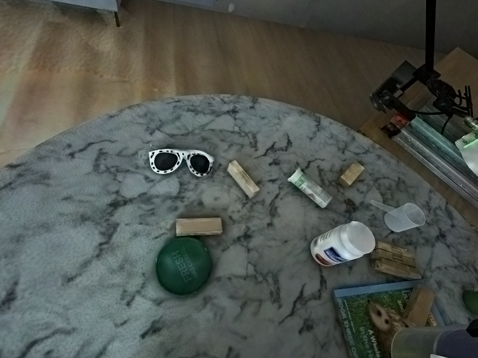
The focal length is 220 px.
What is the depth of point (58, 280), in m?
0.295
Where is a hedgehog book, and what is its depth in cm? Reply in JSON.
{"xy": [385, 307], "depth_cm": 36.8}
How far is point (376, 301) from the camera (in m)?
0.369
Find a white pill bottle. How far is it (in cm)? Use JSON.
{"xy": [321, 246], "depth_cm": 36.3}
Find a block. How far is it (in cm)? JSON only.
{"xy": [417, 319], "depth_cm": 35.3}
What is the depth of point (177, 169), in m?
0.417
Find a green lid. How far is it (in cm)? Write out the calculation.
Location: (182, 270)
Opposite edges: (183, 236), (183, 295)
Size in pixels = 295 - 236 = 59 px
Actual size ≈ 8.4 cm
Depth = focal length · actual size / size in pixels = 220 · 8.4 / 59 = 31.3 cm
